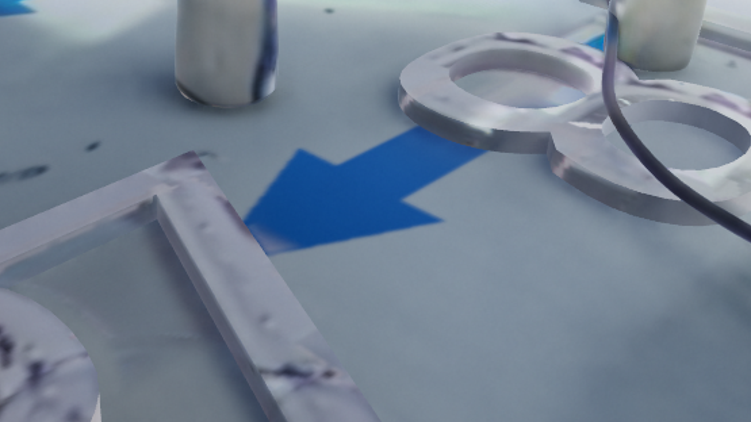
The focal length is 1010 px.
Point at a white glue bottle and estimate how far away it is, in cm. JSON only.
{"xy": [228, 30], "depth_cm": 37.6}
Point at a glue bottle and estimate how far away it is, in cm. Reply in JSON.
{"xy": [671, 6], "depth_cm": 43.4}
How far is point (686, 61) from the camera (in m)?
0.452
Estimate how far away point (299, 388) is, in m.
0.239
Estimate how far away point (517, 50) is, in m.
0.442
